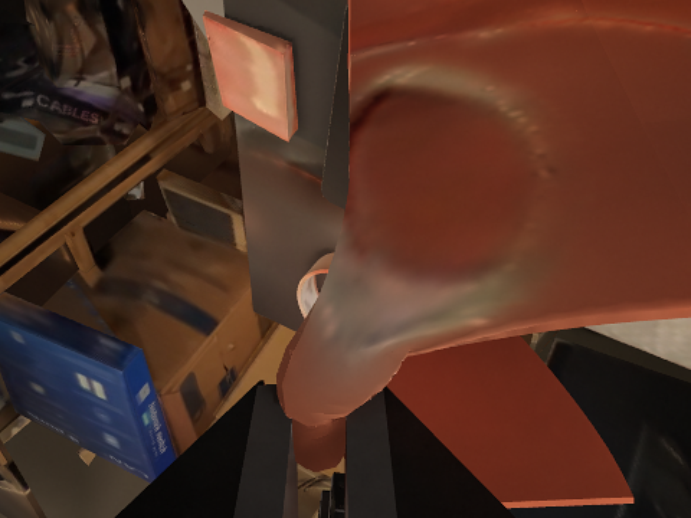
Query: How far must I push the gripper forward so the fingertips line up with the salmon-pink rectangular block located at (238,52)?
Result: approx. 39.2 cm
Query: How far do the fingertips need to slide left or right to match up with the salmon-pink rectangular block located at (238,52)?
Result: left by 6.1 cm
